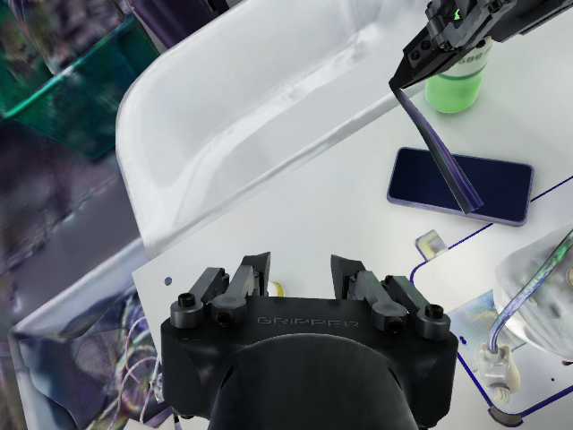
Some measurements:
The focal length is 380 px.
A straight line from the long thin dark strip located at (470, 200) to pixel (224, 74) would be 65.1 centimeters long.
For pixel (224, 74) versus pixel (535, 23), closer to the camera is pixel (535, 23).
The image puts pixel (72, 346) at a depth of 92.5 centimeters.
The depth of the long thin dark strip located at (470, 200) is 25.9 centimeters.
